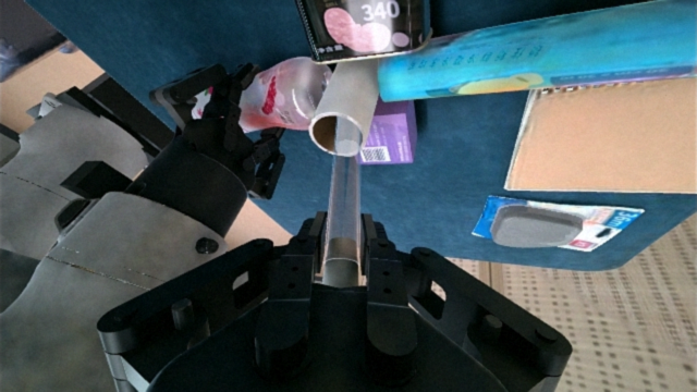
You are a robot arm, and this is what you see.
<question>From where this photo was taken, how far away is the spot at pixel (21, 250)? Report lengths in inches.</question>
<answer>13.9</answer>
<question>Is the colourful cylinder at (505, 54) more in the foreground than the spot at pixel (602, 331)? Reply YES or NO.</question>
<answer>YES</answer>
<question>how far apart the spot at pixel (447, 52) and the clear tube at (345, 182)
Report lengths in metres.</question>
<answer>0.128</answer>
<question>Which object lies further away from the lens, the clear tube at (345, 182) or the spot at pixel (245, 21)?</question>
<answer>spot at pixel (245, 21)</answer>
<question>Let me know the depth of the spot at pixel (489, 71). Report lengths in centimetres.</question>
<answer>17.7</answer>
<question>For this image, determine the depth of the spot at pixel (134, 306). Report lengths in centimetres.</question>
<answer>6.9</answer>
